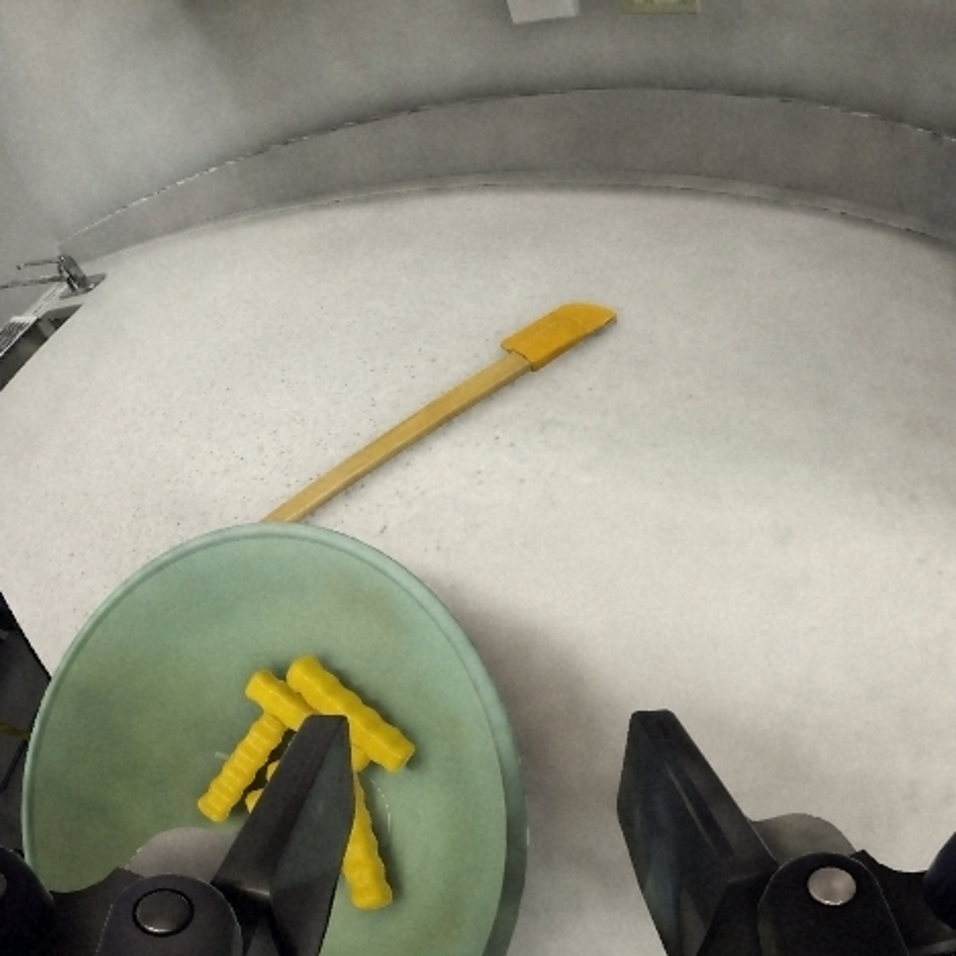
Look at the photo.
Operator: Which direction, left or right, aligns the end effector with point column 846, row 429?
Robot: I'd say right.
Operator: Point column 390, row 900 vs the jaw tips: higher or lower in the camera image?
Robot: Point column 390, row 900 is lower in the camera image.
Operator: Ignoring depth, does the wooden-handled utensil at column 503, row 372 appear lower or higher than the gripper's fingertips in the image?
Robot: In the image, the wooden-handled utensil at column 503, row 372 appears higher than the gripper's fingertips.
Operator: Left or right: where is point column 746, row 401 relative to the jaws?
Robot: My answer: right.
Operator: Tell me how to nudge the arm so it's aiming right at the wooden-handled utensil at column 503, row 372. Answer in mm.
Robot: Shift 17 millimeters to the right and 88 millimeters up.
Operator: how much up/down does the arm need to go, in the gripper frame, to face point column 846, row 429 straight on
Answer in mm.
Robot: Target offset 60 millimeters up.
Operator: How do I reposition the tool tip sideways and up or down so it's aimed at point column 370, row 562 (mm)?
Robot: Needs 28 millimeters to the left and 19 millimeters up to point at point column 370, row 562.
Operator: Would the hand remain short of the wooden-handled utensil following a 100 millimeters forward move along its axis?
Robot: yep
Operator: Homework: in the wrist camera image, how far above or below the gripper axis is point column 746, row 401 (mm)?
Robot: Point column 746, row 401 is 73 millimeters up.
